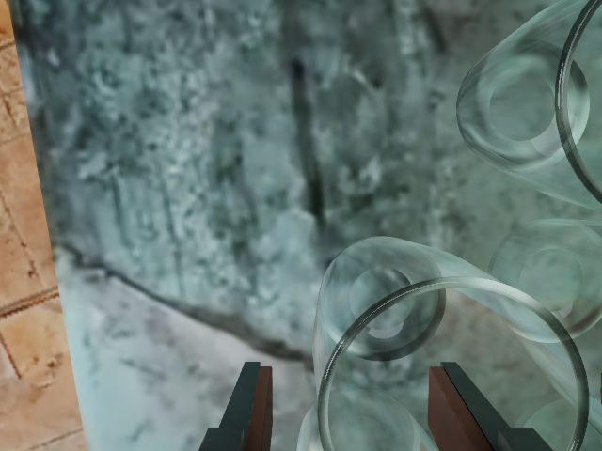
<question>Would you say the surface at (529, 448) or the surface at (468, 381) is farther from the camera? Answer in a sentence.</question>
<answer>The surface at (468, 381) lies farther out.</answer>
<question>Could you tell me how far apart the surface at (239, 407) and the surface at (503, 430) really are? Answer in metres. Answer in a sentence.</question>
<answer>I get 0.052 metres.</answer>
<question>From this vantage point, how far off is the surface at (503, 430)? Answer in metres. Tell me briefly.</question>
<answer>0.114 metres.</answer>
<question>How far away from the viewer does the surface at (506, 437) sit? Answer in metres. Tell me briefly.</question>
<answer>Roughly 0.111 metres from the viewpoint.</answer>
<question>Taking depth into account, what's the distance between the surface at (235, 433) and the surface at (468, 381)? Answer in metres. Answer in a sentence.</question>
<answer>I get 0.061 metres.</answer>
<question>The surface at (235, 433) is how far from the camera? Answer in metres. Tell me briefly.</question>
<answer>Approximately 0.113 metres.</answer>
<question>Looking at this photo, what's the depth of the surface at (239, 407)? Answer in metres. Answer in a sentence.</question>
<answer>It's 0.135 metres away.</answer>
